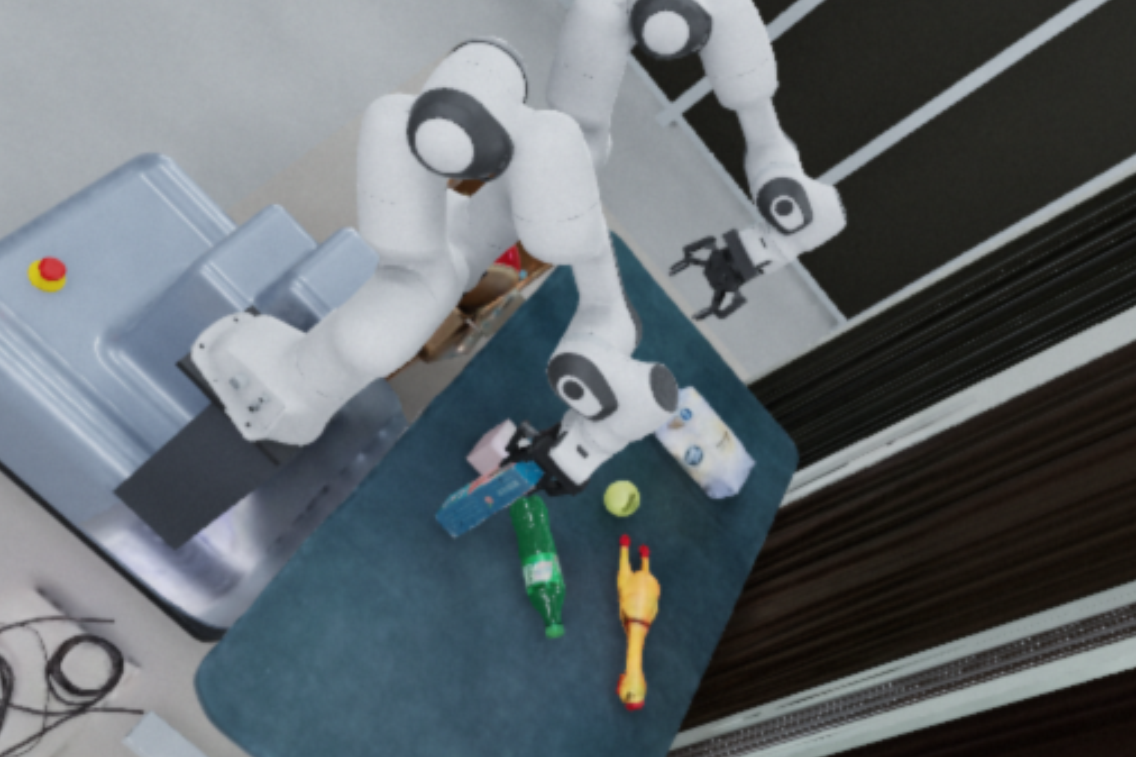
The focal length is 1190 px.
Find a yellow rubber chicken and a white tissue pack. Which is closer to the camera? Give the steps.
Yellow rubber chicken: at (636, 623), depth: about 213.3 cm
White tissue pack: at (699, 423), depth: about 243.1 cm
Depths: 213.3 < 243.1
Closer: yellow rubber chicken
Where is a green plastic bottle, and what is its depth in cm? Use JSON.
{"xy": [544, 564], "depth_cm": 201.2}
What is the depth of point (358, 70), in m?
3.306
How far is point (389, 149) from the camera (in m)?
1.412
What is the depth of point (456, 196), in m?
2.130
